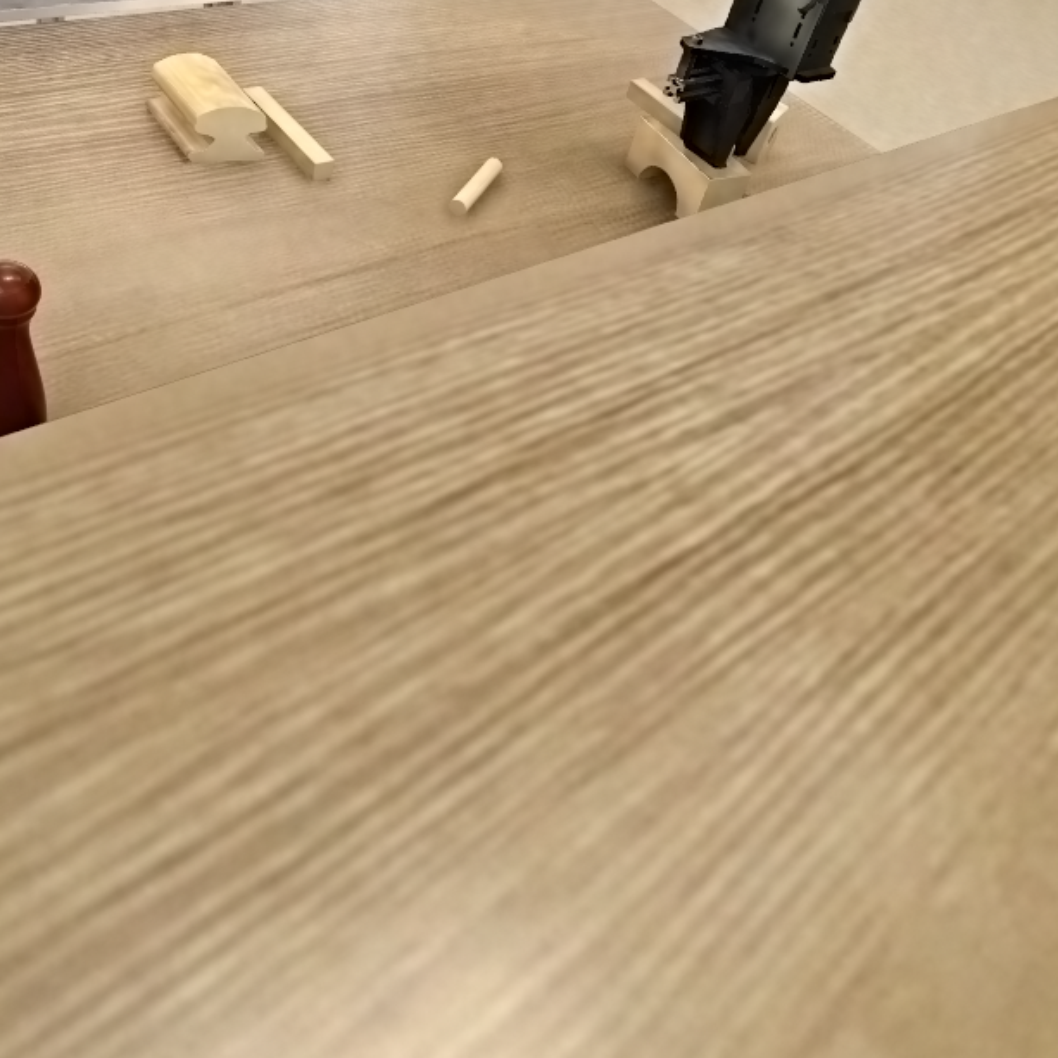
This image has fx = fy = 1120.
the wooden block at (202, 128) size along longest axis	6.0 centimetres
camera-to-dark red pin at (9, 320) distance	31.8 centimetres
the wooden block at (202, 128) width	3.9 centimetres
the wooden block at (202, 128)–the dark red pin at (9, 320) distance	19.9 centimetres
